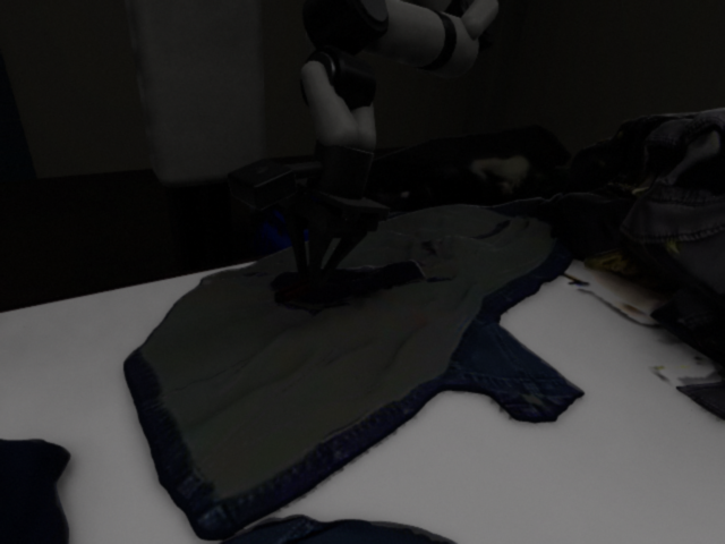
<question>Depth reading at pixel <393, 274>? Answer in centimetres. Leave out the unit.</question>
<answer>62.0</answer>
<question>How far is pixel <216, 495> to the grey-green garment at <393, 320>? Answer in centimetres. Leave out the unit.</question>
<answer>27.3</answer>
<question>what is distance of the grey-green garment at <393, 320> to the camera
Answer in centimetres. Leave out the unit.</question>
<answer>54.3</answer>
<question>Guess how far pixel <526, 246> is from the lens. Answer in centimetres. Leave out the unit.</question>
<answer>75.8</answer>
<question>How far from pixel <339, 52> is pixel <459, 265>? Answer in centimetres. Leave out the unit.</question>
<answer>35.3</answer>
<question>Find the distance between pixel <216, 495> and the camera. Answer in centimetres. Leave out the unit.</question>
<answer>34.0</answer>
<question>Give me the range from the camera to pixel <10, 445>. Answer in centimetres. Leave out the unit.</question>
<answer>33.2</answer>
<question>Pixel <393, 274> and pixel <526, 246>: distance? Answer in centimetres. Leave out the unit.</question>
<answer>27.3</answer>
